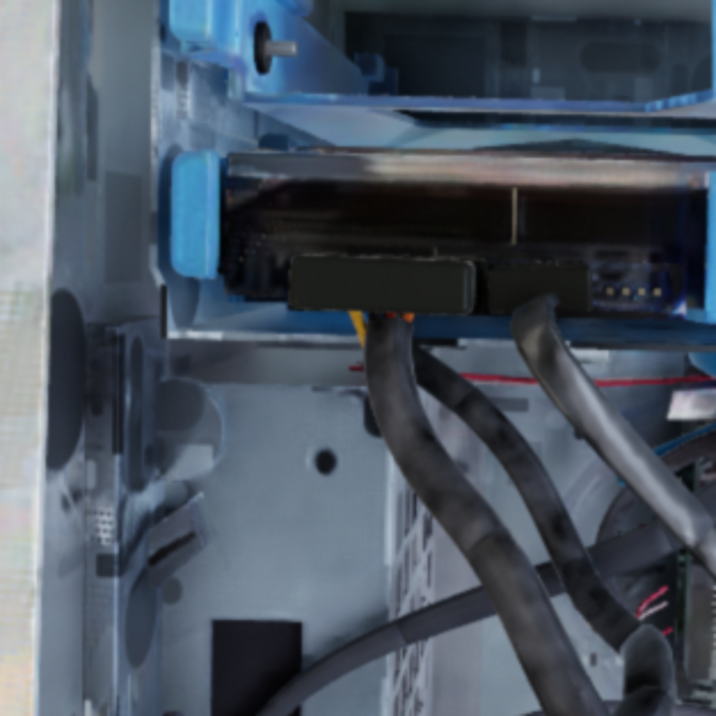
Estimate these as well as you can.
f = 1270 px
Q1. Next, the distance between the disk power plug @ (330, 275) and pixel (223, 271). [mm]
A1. Around 28 mm.

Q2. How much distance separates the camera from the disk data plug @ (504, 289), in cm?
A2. That's 16.4 cm.

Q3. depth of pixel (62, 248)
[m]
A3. It's roughly 0.202 m from the lens.

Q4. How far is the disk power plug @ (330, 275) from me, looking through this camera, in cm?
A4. 16.5 cm or so.

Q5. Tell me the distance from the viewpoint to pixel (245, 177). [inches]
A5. Maybe 7.1 in.

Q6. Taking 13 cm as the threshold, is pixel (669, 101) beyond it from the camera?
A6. Yes

